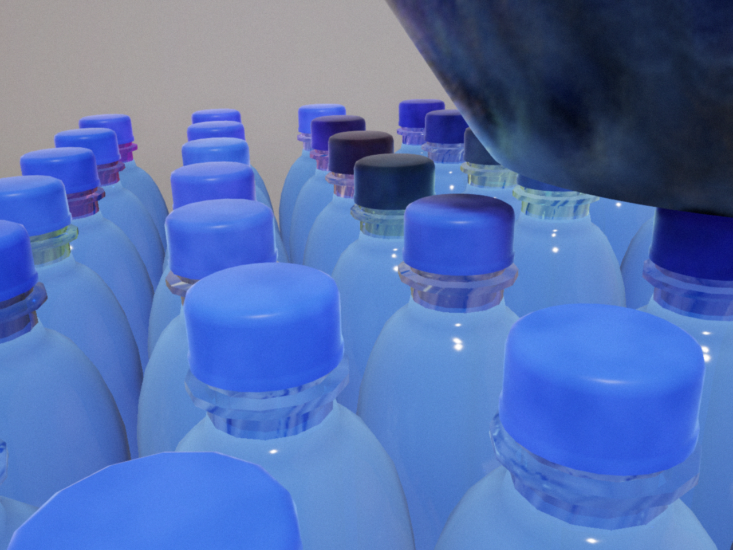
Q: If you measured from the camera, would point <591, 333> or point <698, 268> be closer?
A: Point <591, 333>
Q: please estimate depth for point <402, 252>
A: 180mm
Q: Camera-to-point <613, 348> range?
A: 98mm
